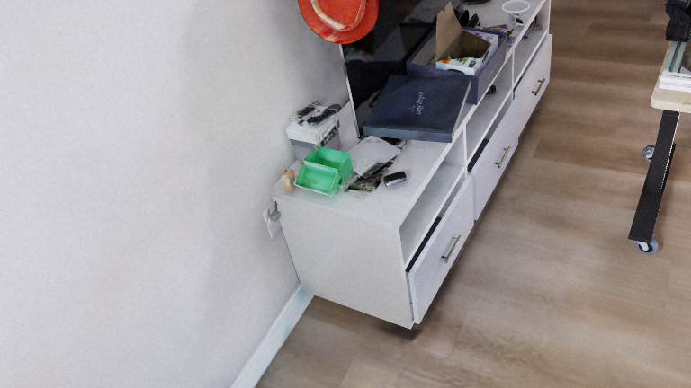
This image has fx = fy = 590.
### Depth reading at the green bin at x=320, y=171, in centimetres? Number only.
184

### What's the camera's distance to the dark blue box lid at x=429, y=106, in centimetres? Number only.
185

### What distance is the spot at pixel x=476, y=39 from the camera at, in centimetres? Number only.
219

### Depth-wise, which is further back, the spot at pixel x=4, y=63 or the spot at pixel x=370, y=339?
spot at pixel x=370, y=339

